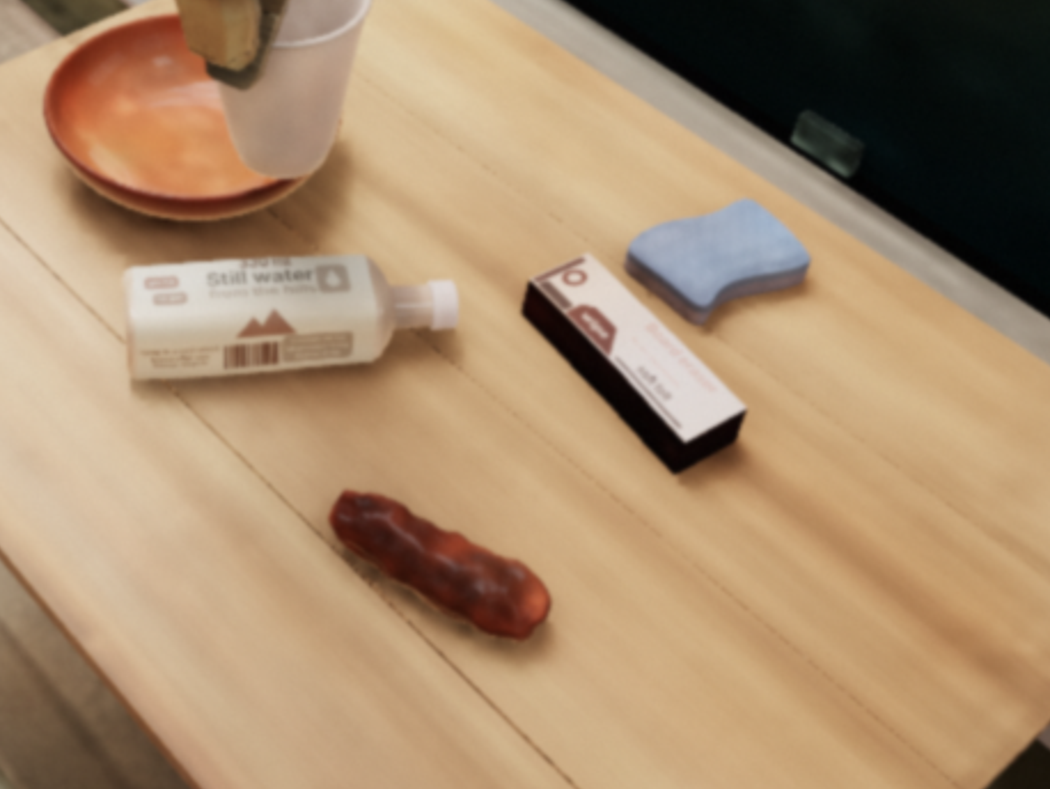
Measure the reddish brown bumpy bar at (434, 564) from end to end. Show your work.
Real size: about 13.2 cm
Edges: (328, 513), (545, 618)
Size in pixels = sqrt((545 - 328)^2 + (618 - 513)^2) = 241 px
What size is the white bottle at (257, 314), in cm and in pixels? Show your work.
Real size: about 19.4 cm
Edges: (123, 324), (433, 302)
Size in pixels = sqrt((433 - 123)^2 + (324 - 302)^2) = 311 px
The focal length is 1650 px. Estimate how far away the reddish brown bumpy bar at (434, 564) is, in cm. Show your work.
Distance from the camera = focal length * real size / size in pixels = 1650 * 13.2 / 241 = 90.4 cm
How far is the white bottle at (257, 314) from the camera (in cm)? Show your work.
Distance from the camera = focal length * real size / size in pixels = 1650 * 19.4 / 311 = 102.9 cm
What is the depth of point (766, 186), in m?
1.18
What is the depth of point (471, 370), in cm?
104.2
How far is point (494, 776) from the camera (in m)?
0.84
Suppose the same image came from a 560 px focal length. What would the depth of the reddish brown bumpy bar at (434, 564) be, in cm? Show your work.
Distance from the camera = focal length * real size / size in pixels = 560 * 13.2 / 241 = 30.7 cm
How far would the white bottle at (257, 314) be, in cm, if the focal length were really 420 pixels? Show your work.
Distance from the camera = focal length * real size / size in pixels = 420 * 19.4 / 311 = 26.2 cm
